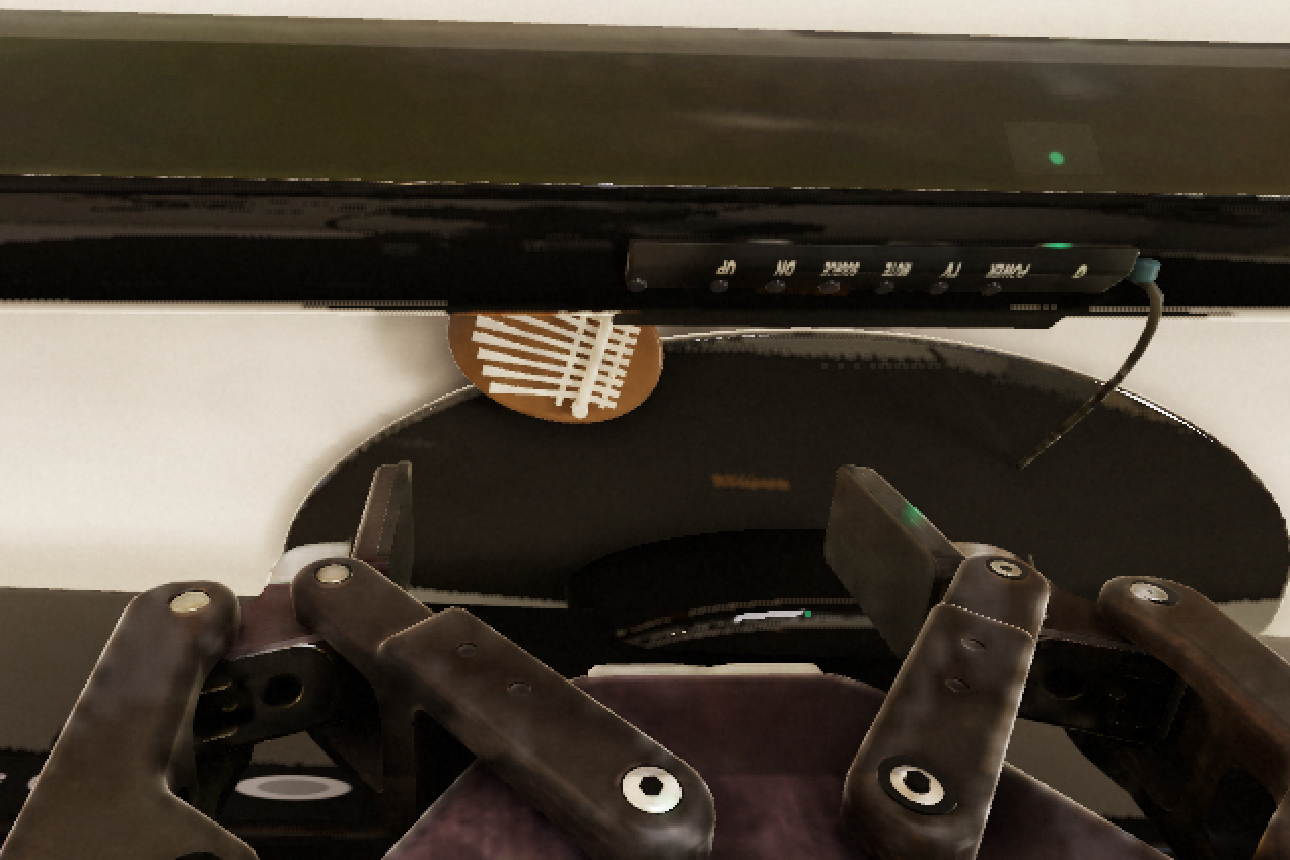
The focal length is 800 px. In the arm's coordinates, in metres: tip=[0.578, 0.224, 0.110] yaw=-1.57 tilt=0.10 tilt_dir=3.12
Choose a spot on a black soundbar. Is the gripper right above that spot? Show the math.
Black soundbar: at (676, 130)
Going straight down, the gripper lands at: (576, 339)
Gap right in the picture ≈ 0.014 m
Gap up in the picture ≈ 0.069 m
Picture right, in the arm's axes = (cos(yaw), sin(yaw)) = (cos(-1.57), sin(-1.57)) = (0.001, -1.000)
Picture up, in the arm's axes = (-sin(yaw), cos(yaw)) = (1.000, 0.001)
Move = gap right * picture right + gap up * picture up = 0.014 * (0.001, -1.000) + 0.069 * (1.000, 0.001) = (0.069, -0.014) m
Goal = tip + move = (0.578, 0.224) + (0.069, -0.014) = (0.647, 0.210) m
Length of the move = sqrt(0.069^2 + (-0.014)^2) = 0.070 m
Lined up (within 0.02 m)? 0.070 >= 0.02, so no
